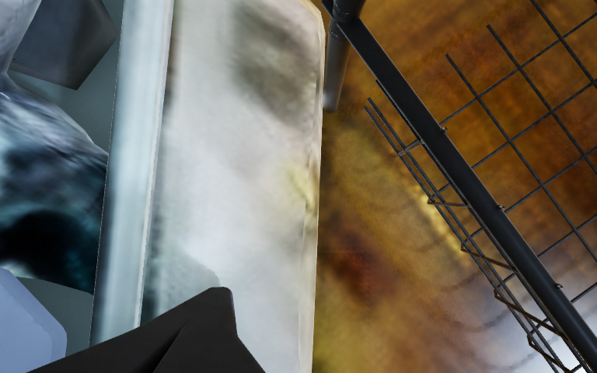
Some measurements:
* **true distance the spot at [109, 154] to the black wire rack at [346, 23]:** 4.3 cm.
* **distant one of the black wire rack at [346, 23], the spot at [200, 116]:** The spot at [200, 116].
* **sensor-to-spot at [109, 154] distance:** 7.8 cm.
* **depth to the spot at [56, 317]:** 12.6 cm.
